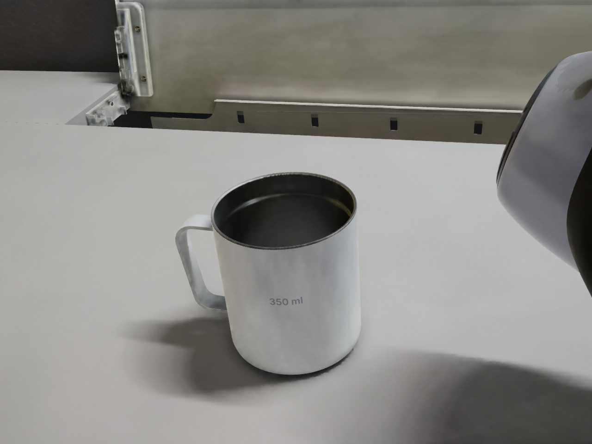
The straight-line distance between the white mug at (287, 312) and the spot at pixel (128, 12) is 605 mm.
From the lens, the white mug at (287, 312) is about 361 mm away.
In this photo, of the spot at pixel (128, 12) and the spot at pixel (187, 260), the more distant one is the spot at pixel (128, 12).
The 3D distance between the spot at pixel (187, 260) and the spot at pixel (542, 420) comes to 226 mm.
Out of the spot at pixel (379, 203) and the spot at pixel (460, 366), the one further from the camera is the spot at pixel (379, 203).
